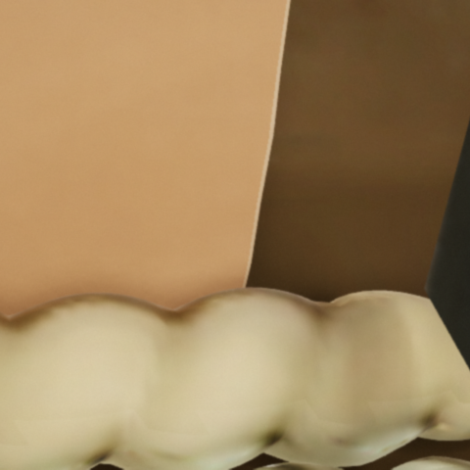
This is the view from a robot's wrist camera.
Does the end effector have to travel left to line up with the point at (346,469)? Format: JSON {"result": false}
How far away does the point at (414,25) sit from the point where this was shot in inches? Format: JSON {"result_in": 5.5}
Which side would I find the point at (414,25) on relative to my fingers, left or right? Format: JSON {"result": "right"}
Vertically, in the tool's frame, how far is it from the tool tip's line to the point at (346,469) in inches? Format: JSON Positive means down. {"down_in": 1.9}
